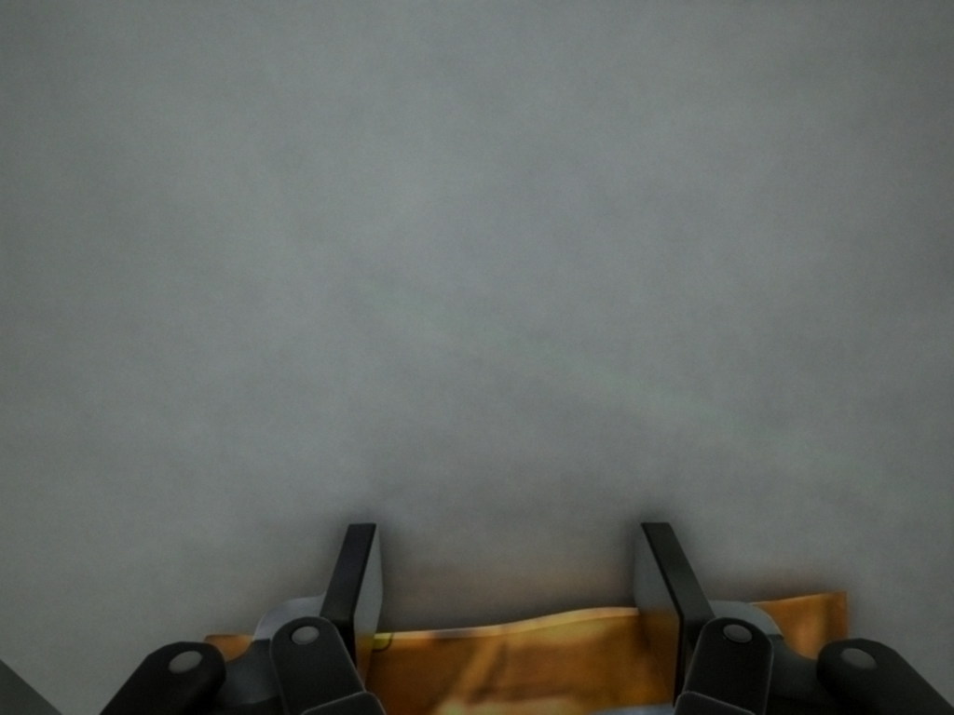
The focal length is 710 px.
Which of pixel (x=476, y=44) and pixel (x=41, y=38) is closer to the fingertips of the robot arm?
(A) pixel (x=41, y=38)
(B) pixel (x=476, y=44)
B
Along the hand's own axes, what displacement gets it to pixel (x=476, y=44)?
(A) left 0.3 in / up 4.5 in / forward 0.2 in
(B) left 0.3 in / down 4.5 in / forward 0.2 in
A
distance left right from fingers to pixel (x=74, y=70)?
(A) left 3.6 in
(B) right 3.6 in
A
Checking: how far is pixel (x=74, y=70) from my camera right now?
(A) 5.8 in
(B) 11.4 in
A
